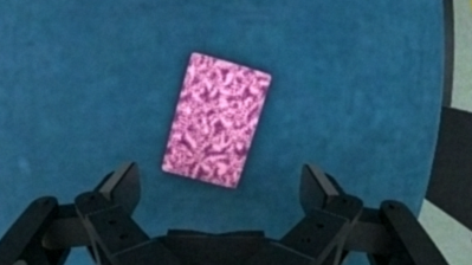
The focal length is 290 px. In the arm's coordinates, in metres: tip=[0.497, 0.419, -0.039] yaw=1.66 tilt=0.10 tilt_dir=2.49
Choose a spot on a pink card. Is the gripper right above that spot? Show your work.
Pink card: at (211, 149)
Going straight down, the gripper lands at: (216, 149)
Offset right in the picture: about -0.004 m
Offset up in the picture: about -0.001 m
Picture right, in the arm's axes = (cos(yaw), sin(yaw)) = (cos(1.66), sin(1.66)) = (-0.089, 0.996)
Picture up, in the arm's axes = (-sin(yaw), cos(yaw)) = (-0.996, -0.089)
Move = offset right * picture right + offset up * picture up = -0.004 * (-0.089, 0.996) + (-0.001) * (-0.996, -0.089) = (0.001, -0.004) m
Target = tip + move = (0.497, 0.419) + (0.001, -0.004) = (0.498, 0.415) m
Length of the move = sqrt(0.001^2 + (-0.004)^2) = 0.004 m
Lined up (within 0.02 m)? 0.004 < 0.02, so yes
